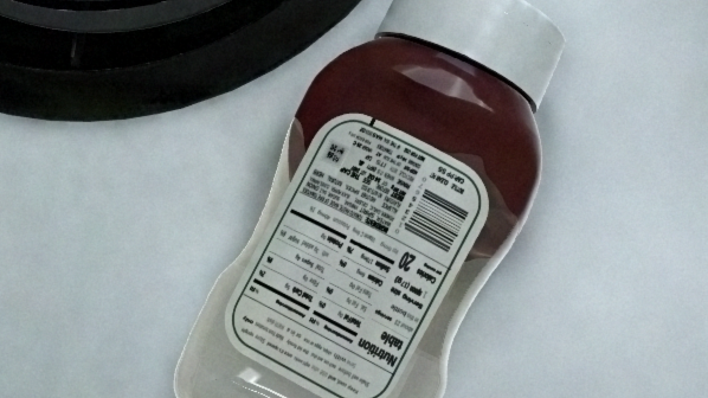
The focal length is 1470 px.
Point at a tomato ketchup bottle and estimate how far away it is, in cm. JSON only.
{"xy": [422, 198], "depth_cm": 41.2}
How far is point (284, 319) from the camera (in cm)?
41.4
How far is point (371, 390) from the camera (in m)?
0.408
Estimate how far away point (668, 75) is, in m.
0.462
